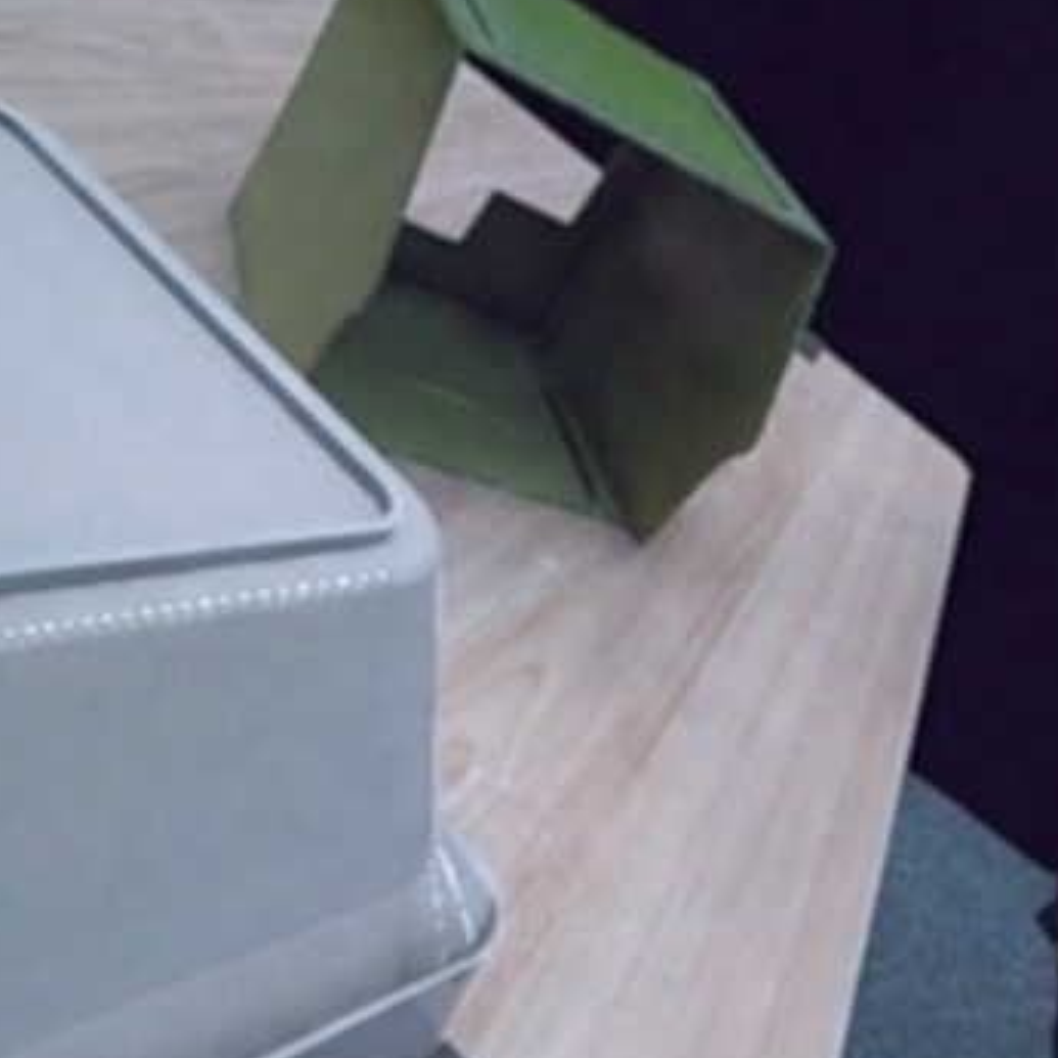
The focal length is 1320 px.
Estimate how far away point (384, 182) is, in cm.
36.3
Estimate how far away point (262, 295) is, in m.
0.422
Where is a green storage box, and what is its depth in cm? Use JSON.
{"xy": [501, 320], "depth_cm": 55.1}
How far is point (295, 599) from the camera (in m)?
0.149
